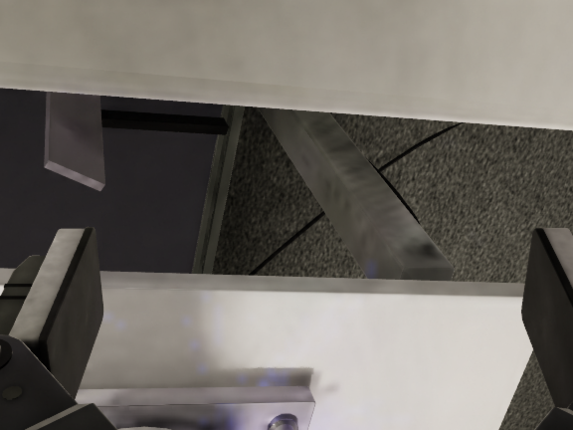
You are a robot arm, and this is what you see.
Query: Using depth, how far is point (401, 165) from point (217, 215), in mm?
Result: 385 millimeters
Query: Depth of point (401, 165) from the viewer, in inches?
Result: 57.1 inches
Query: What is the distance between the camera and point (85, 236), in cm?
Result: 15.9 centimeters
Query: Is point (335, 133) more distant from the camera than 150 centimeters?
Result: Nope
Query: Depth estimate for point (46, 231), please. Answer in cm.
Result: 107.2 centimeters
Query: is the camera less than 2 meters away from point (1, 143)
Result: Yep
